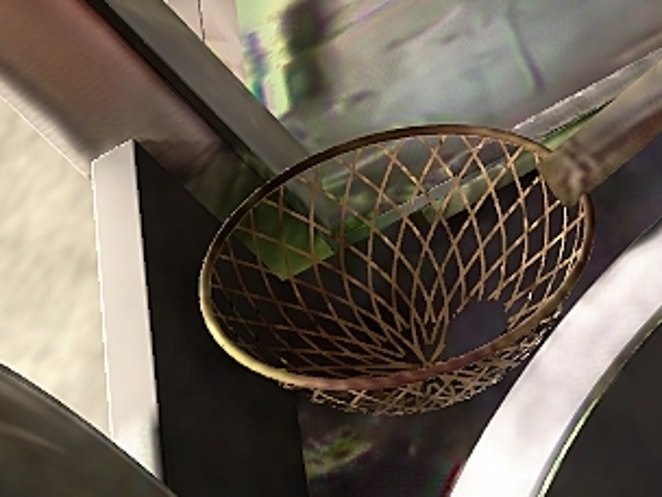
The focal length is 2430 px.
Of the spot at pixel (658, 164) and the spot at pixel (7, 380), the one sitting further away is the spot at pixel (658, 164).
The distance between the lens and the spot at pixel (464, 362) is 74.4 cm.
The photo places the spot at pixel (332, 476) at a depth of 82.6 cm.
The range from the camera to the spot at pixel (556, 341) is 80.0 cm.
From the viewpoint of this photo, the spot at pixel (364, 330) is 84.0 cm away.
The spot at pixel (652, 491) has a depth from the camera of 80.2 cm.
